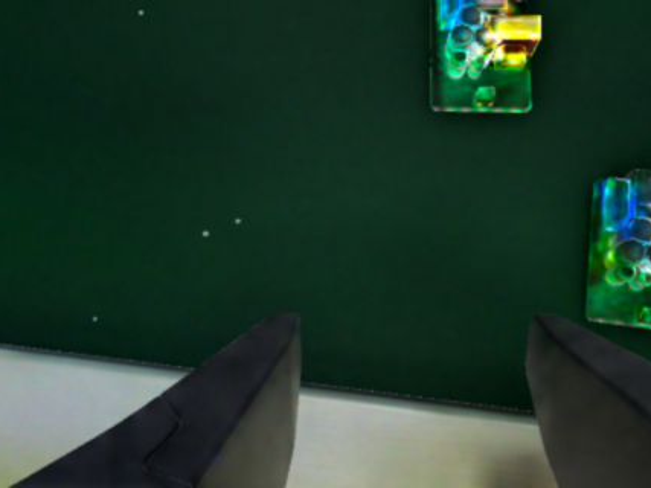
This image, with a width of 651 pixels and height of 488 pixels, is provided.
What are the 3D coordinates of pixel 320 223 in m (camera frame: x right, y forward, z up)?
(-0.001, 0.199, 0.006)

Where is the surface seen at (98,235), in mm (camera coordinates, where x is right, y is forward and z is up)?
(-68, 201, 3)

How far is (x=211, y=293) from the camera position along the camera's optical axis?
0.196m

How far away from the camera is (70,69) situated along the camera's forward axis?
0.213 m

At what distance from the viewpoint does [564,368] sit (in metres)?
0.089

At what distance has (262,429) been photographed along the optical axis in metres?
0.079

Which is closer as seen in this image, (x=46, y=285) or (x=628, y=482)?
(x=628, y=482)

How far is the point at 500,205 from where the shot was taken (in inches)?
7.78

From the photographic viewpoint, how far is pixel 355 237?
197mm

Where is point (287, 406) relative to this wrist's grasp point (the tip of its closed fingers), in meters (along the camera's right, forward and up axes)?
(-0.020, -0.016, -0.006)

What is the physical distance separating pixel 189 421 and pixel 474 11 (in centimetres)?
16.4

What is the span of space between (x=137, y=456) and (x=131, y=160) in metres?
0.157

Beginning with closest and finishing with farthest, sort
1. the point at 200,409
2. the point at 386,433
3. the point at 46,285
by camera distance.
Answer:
the point at 200,409 → the point at 386,433 → the point at 46,285

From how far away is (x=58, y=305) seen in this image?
0.197 meters

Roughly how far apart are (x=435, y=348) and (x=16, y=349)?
114 millimetres

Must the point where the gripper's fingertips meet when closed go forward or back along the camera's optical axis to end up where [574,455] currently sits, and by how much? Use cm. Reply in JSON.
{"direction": "back", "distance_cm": 2.1}

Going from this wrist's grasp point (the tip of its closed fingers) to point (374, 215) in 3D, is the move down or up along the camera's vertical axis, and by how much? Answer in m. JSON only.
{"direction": "up", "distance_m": 0.025}

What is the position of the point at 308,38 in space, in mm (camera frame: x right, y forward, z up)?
(-5, 212, 65)

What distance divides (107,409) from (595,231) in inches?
5.66

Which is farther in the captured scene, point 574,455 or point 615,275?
point 615,275

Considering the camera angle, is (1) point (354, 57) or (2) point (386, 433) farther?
(1) point (354, 57)

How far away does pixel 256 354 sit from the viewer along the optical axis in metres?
0.087

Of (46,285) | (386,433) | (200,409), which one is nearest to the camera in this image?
(200,409)

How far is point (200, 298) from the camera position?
7.70 inches

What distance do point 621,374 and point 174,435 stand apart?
53 mm

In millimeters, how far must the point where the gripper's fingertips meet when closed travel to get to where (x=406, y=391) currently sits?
83

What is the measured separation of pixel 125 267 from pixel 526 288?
11.8 centimetres
